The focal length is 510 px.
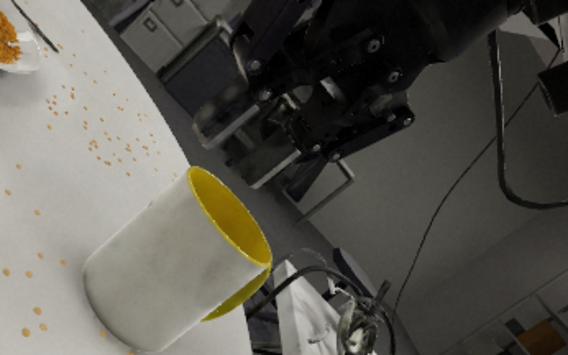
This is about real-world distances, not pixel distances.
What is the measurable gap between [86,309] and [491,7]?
0.272 m

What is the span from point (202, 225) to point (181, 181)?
3.5 cm

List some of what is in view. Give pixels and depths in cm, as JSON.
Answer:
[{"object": "white mug", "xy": [151, 276], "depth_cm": 29.2}, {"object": "white plate", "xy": [22, 30], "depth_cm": 46.8}]

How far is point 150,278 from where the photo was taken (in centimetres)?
29.3

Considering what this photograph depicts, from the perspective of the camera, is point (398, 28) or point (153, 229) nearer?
point (398, 28)

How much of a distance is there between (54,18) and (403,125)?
50.2 centimetres

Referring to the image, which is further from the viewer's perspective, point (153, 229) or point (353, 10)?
point (153, 229)

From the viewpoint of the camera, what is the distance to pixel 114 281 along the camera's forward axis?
0.298 m

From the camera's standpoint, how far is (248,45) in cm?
24.2

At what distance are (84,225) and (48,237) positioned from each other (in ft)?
0.150

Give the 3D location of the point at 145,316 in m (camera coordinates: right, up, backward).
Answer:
(-0.083, -0.083, -0.298)

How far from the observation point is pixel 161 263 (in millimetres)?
291

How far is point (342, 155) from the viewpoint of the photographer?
31.5 centimetres

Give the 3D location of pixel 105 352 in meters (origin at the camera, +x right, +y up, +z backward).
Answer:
(-0.104, -0.103, -0.287)

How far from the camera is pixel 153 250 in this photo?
293 millimetres

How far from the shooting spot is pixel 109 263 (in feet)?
0.996

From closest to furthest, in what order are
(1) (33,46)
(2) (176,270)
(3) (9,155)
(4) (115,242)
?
(2) (176,270), (4) (115,242), (3) (9,155), (1) (33,46)

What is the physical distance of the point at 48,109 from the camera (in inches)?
17.30
